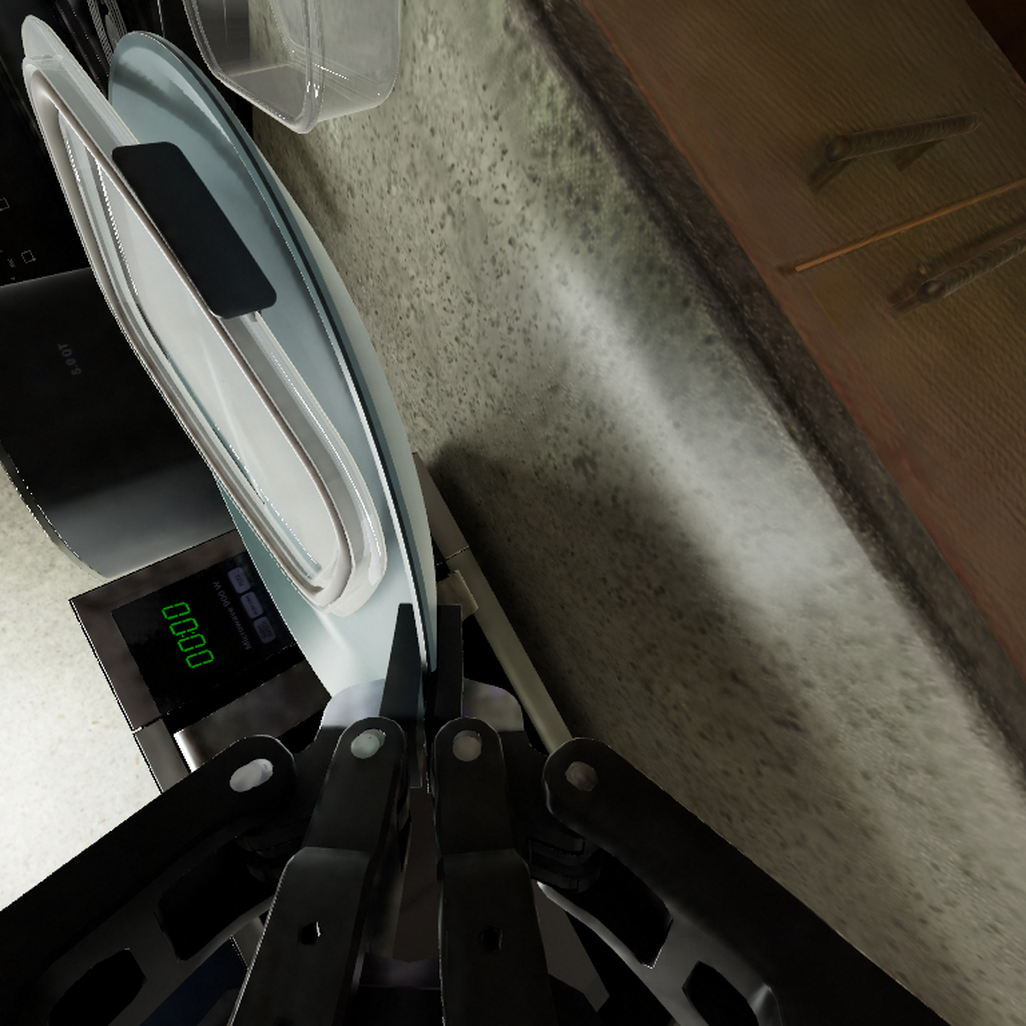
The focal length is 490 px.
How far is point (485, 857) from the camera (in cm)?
6.7
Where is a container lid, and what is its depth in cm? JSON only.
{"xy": [136, 207], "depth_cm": 12.4}
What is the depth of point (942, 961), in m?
0.23
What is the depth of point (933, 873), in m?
0.22
